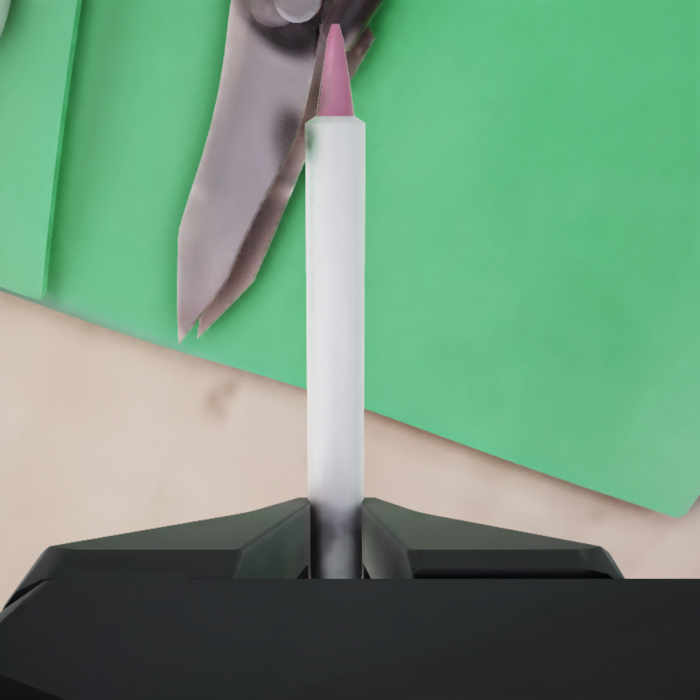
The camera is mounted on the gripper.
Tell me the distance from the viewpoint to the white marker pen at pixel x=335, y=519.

0.138 metres

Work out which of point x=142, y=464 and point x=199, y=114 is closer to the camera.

Point x=199, y=114

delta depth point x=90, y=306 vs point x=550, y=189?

0.031 metres

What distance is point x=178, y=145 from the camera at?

0.202 metres

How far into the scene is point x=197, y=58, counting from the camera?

0.193 metres

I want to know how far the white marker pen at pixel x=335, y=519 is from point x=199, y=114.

0.108 metres

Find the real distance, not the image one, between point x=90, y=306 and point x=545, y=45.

0.132 metres

